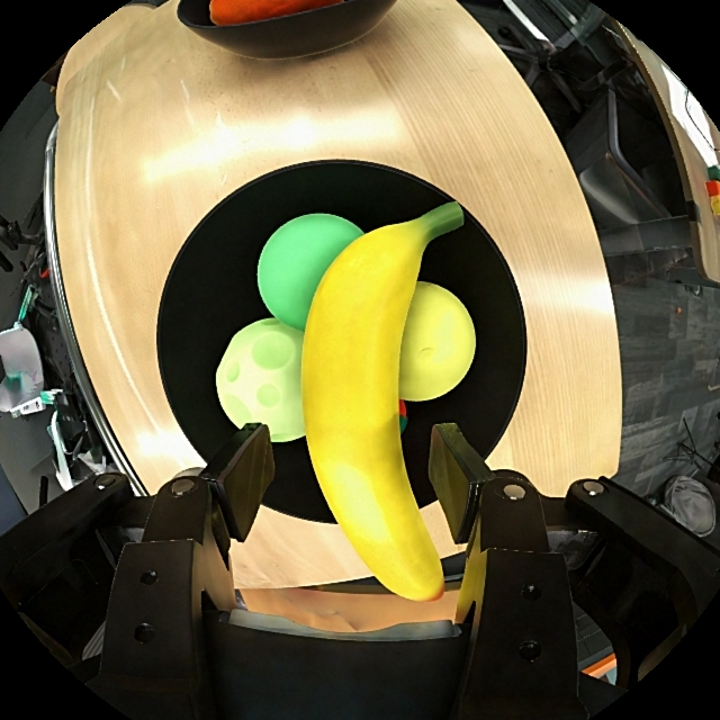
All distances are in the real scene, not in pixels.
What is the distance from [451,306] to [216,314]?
0.408 feet

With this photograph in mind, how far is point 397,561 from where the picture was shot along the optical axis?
3.83 inches

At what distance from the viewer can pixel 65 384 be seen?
0.337 m

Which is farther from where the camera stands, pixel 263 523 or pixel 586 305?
pixel 263 523

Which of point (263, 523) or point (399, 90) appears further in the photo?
point (263, 523)

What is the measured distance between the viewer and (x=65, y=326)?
0.205m

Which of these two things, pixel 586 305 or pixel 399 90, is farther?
pixel 586 305

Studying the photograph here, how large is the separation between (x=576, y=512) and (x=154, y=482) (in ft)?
0.996

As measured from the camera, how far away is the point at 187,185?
0.522 feet

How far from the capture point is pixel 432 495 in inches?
5.20

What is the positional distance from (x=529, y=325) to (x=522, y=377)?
8.0 centimetres

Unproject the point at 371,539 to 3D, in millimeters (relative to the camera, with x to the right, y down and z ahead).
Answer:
(5, 69, 98)

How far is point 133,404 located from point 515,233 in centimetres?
32.1

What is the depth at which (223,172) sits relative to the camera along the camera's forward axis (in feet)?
0.518

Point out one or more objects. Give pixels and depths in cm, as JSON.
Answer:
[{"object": "black bowl", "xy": [306, 41], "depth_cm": 10.4}, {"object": "yellow toy banana", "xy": [354, 371], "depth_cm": 9.1}]

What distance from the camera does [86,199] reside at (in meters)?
0.157

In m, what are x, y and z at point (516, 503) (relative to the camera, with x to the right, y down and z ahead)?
(0.031, 0.028, 0.047)

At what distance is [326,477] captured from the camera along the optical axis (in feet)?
0.327
